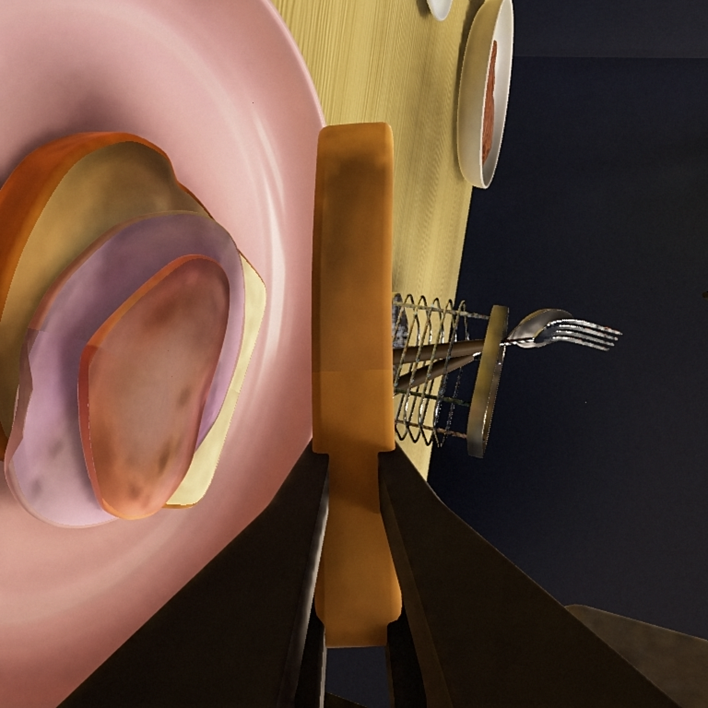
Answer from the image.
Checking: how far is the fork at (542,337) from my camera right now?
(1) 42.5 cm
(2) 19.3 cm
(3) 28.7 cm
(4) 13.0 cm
(1)
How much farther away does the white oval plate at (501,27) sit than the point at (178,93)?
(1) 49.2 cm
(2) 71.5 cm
(1)
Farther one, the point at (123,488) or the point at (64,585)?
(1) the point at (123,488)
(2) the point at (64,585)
(2)
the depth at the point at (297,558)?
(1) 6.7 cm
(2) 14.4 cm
(1)
